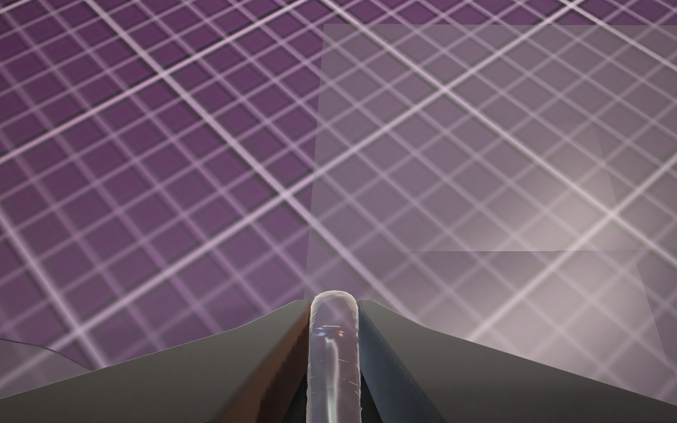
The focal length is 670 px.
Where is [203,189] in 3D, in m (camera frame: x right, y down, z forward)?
(-0.030, -0.005, 0.148)

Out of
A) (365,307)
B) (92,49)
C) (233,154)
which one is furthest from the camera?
(92,49)

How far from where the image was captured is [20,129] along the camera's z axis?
15.8 centimetres

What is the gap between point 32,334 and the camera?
0.128 m

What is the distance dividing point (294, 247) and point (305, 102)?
0.137 ft

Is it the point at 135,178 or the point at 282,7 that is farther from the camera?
the point at 282,7

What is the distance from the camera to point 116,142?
15.6cm

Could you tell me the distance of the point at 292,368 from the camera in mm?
85

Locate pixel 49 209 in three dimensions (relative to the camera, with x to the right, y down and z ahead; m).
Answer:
(-0.062, 0.000, 0.145)

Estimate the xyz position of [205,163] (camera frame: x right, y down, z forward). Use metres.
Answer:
(-0.030, -0.011, 0.152)

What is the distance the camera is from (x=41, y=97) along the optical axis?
16.4 cm

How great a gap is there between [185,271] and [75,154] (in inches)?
1.69

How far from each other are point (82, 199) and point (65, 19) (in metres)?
0.063

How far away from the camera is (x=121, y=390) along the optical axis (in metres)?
0.051

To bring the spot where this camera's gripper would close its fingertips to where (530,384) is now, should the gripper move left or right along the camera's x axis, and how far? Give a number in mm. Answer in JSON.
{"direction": "right", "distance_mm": 16}

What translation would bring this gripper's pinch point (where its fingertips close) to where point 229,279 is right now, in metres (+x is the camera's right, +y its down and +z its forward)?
(-0.021, -0.008, 0.015)

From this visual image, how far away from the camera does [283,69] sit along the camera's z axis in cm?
17.0

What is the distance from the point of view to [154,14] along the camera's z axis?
18.2cm

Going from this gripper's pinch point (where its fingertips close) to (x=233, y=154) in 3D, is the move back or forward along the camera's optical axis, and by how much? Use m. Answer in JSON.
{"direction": "forward", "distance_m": 0.034}

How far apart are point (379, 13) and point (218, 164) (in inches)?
2.59

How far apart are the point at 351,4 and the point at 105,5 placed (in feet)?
0.223

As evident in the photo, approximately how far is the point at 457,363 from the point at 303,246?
8.0cm

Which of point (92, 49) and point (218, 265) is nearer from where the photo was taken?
point (218, 265)

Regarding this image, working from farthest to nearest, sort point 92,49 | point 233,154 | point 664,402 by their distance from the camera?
point 92,49, point 233,154, point 664,402

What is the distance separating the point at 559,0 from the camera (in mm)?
186

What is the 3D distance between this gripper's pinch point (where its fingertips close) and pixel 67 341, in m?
0.051

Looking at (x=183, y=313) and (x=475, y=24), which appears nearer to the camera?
(x=183, y=313)
